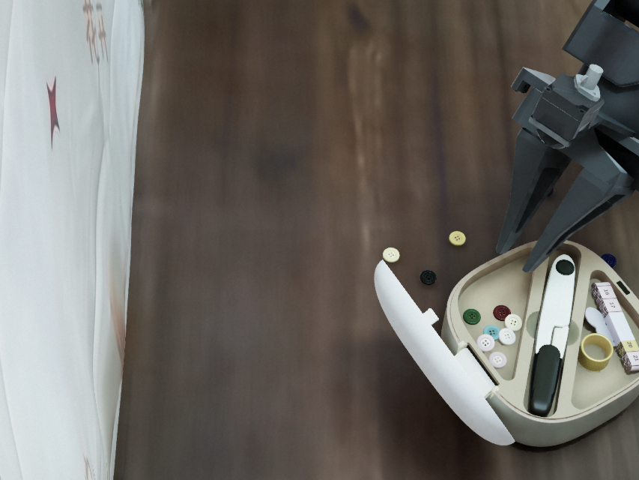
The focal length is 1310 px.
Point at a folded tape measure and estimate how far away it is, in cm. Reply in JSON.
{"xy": [632, 357], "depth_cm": 79.6}
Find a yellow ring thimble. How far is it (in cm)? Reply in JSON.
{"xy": [602, 344], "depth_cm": 80.3}
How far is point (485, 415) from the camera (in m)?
0.68
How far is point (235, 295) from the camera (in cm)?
84.6
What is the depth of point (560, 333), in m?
0.80
